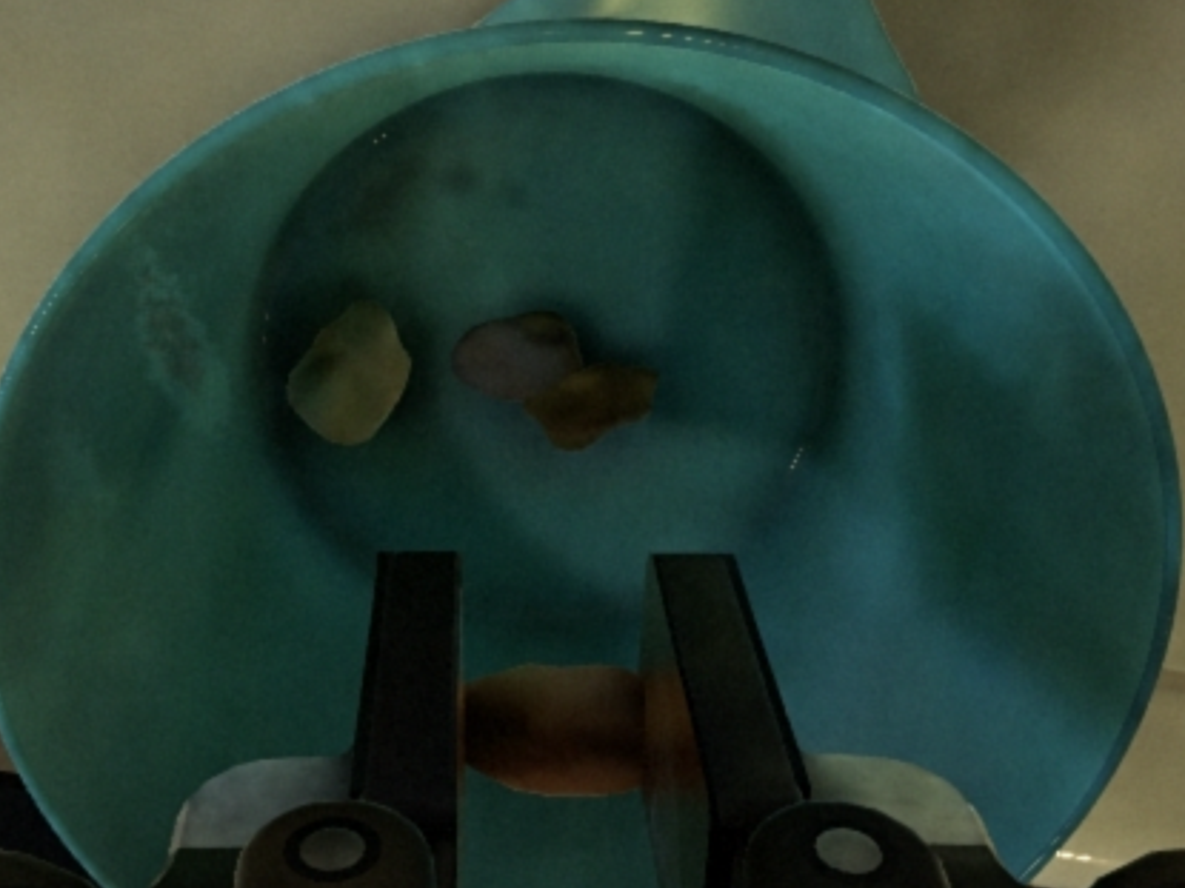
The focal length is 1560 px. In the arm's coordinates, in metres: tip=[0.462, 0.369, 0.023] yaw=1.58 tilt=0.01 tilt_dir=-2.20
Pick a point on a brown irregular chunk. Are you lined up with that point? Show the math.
Brown irregular chunk: pixel (598, 392)
Where the gripper would land: (539, 422)
Offset right in the picture ≈ 0.006 m
Offset up in the picture ≈ 0.007 m
Picture right, in the arm's axes = (cos(yaw), sin(yaw)) = (cos(1.58), sin(1.58)) = (-0.009, 1.000)
Picture up, in the arm's axes = (-sin(yaw), cos(yaw)) = (-1.000, -0.009)
Move = offset right × picture right + offset up × picture up = 0.006 × (-0.009, 1.000) + 0.007 × (-1.000, -0.009) = (-0.007, 0.006) m
New position = tip + move = (0.462, 0.369) + (-0.007, 0.006) = (0.455, 0.375) m
Distance to move = √((-0.007)² + 0.006²) = 0.009 m
Lined up (within 0.02 m)? 0.009 < 0.02, so yes
